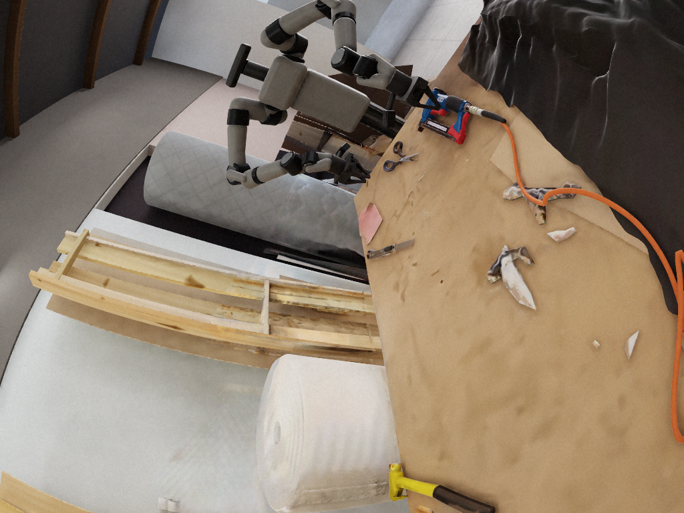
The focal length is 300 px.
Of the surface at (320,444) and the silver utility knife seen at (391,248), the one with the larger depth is the silver utility knife seen at (391,248).
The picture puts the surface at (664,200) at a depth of 20.5 centimeters.
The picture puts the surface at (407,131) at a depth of 88.7 centimeters.
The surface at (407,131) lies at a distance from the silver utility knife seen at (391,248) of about 40.5 centimeters.
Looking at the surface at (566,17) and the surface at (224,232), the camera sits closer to the surface at (566,17).
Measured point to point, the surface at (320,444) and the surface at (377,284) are 44.0 centimeters apart.
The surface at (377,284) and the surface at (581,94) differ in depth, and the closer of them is the surface at (581,94).
